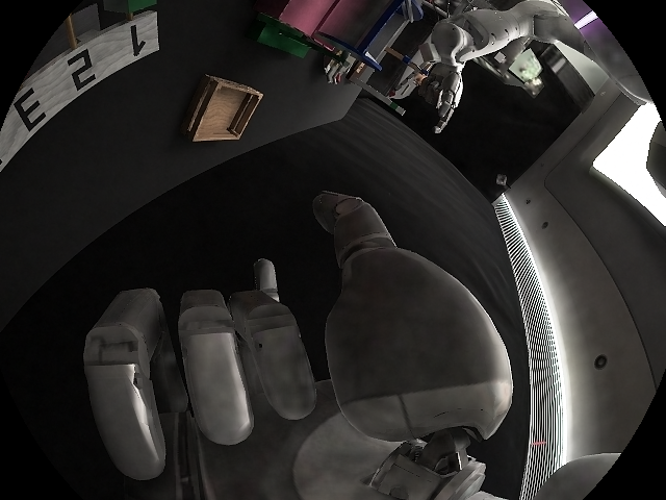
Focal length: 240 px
Which of the two, the crate near <221, 105> or the point at <82, 236>, is further from the camera?
[A] the crate near <221, 105>
[B] the point at <82, 236>
Answer: A
If I'm looking through this camera, how far away is the point at <170, 184>?
[A] 59.4 centimeters
[B] 18.3 centimeters
[C] 32.9 centimeters
Answer: C
Could you check if the point at <262, 55> is closer to the camera than 13 centimeters?
[A] Yes
[B] No
Answer: B
Depth of the rotating drum near <365, 19> from the viewer?
[A] 37.3 centimeters
[B] 5.3 centimeters
[C] 19.5 centimeters
[D] 10.2 centimeters
Answer: C
How far away from the viewer does the point at <178, 139> sit?
[A] 15.3 centimeters
[B] 27.8 centimeters
Answer: B
From the camera's point of view, is the point at <205, 121> more than 23 centimeters away?
[A] Yes
[B] No
Answer: A
